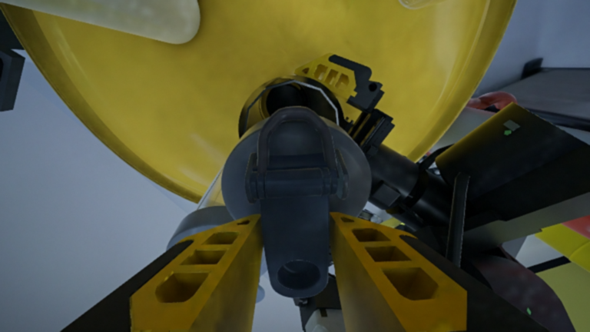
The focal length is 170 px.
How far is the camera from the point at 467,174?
0.410 ft

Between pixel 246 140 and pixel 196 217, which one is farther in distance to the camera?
pixel 196 217

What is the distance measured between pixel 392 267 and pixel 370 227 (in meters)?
0.024

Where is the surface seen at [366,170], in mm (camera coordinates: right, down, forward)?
(41, 3, 98)

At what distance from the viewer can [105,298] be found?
4.0cm

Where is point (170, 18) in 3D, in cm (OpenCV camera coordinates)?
(-10.8, -12.9, 15.0)

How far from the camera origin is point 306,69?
156 millimetres

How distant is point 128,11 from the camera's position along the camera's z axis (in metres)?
0.113

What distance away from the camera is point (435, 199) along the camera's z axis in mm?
147

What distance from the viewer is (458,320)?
0.033m

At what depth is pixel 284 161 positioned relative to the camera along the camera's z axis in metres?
0.080

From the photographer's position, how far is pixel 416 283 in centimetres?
4.9

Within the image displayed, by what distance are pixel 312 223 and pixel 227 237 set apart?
0.122 feet

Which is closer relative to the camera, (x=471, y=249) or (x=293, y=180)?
(x=293, y=180)

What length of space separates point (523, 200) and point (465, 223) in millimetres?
31

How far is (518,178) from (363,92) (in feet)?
0.363

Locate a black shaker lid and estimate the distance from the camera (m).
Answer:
(314, 154), 0.086 m

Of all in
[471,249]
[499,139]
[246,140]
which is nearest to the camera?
[246,140]
